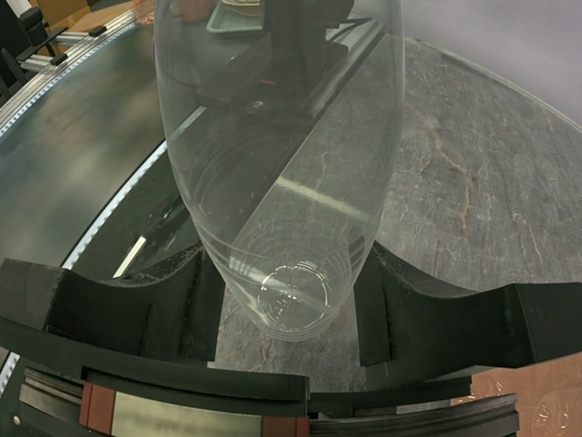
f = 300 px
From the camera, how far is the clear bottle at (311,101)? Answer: 41 millimetres.
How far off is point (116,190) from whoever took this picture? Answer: 272 millimetres.
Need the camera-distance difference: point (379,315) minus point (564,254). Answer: -138 millimetres.
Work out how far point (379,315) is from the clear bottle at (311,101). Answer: 84 millimetres.
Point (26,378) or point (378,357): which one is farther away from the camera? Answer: Point (378,357).
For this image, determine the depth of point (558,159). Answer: 312 millimetres.
